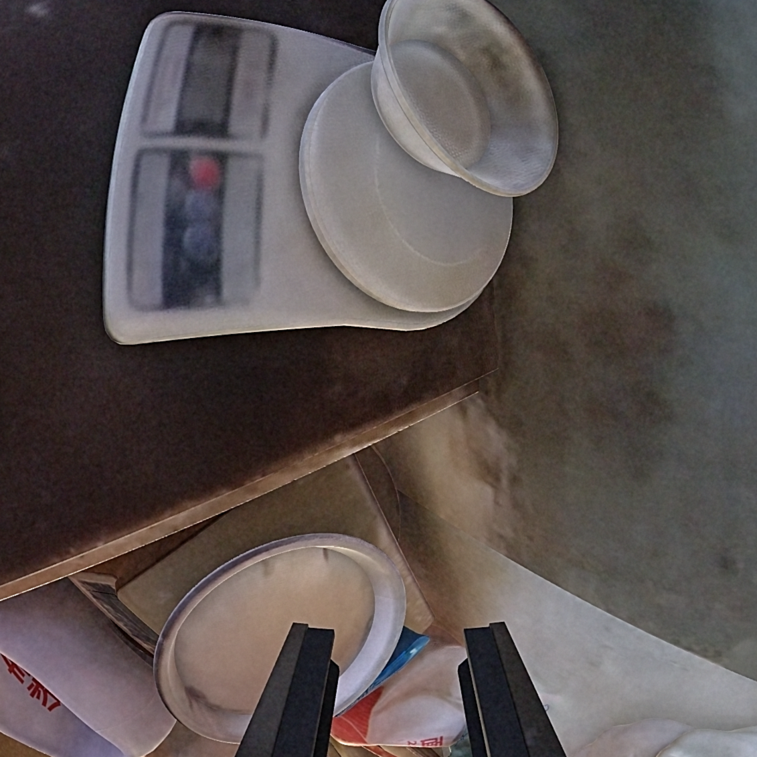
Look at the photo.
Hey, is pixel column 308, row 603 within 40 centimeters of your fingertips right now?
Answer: yes
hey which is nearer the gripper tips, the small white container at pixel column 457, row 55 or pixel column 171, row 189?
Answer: pixel column 171, row 189
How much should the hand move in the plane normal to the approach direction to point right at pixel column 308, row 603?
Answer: 6.4 centimeters left, then 10.1 centimeters down
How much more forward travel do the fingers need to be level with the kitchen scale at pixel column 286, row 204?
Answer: 7.5 centimeters
